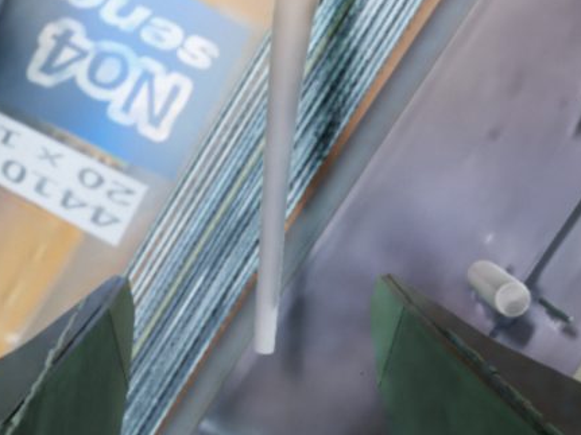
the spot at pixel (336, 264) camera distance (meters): 0.25
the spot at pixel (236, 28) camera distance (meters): 0.28
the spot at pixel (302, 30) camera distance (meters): 0.15
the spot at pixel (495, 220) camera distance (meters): 0.25
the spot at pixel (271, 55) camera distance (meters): 0.15
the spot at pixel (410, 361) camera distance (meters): 0.10
